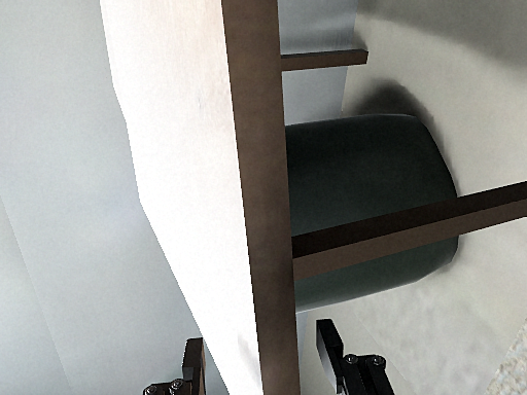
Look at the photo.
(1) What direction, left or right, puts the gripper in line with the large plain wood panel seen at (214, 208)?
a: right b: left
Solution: b
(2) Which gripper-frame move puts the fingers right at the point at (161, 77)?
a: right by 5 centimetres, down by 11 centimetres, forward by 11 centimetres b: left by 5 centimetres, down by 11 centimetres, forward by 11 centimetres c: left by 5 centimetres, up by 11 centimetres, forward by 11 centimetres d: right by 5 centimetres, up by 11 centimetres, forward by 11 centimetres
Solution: c
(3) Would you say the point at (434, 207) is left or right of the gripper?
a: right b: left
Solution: a
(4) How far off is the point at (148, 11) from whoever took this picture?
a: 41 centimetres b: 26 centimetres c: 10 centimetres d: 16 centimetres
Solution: b
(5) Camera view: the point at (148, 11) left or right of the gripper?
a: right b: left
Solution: b
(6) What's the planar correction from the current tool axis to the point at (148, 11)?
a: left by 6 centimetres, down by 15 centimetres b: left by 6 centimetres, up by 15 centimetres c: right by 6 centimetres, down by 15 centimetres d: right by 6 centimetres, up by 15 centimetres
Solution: b
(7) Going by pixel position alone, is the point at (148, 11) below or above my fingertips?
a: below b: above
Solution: b
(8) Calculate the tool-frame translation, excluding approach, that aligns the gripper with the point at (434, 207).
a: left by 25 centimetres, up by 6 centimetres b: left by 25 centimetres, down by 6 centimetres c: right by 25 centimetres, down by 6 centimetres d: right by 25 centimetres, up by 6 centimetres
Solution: c
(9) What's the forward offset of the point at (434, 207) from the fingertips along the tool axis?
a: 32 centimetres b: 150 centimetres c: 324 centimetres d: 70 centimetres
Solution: a
